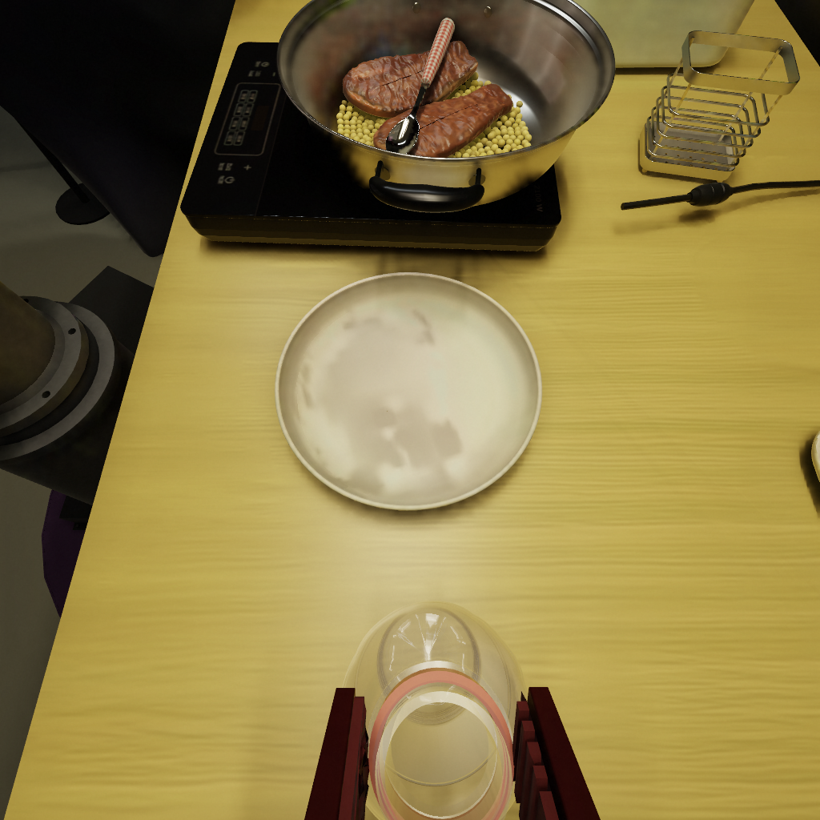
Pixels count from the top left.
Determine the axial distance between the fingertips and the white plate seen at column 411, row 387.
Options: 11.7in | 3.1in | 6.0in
11.7in

